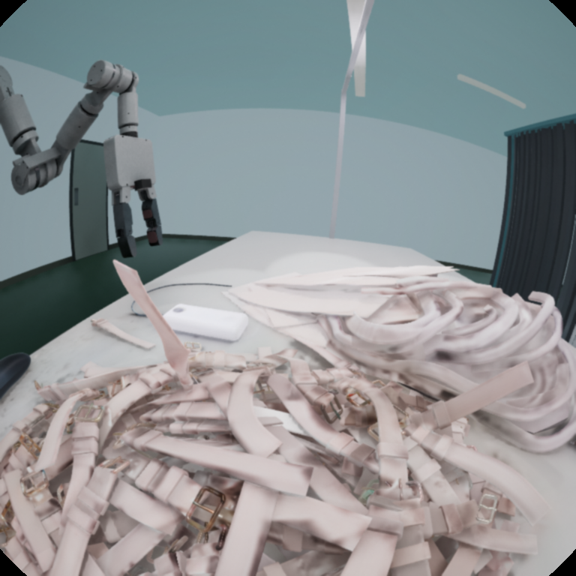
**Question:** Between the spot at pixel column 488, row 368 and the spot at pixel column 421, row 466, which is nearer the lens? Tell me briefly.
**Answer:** Going with the spot at pixel column 421, row 466.

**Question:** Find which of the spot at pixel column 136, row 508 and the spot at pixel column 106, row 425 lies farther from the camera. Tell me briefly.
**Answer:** The spot at pixel column 106, row 425.

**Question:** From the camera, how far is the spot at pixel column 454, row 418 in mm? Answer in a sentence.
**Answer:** I'd estimate 171 millimetres.

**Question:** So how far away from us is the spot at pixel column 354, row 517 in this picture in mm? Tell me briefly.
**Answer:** Somewhere near 96 millimetres.

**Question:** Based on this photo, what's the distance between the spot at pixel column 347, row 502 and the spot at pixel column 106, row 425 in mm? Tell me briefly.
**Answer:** Around 187 millimetres.

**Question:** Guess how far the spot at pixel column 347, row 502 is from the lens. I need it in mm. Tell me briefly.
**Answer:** Around 113 millimetres.

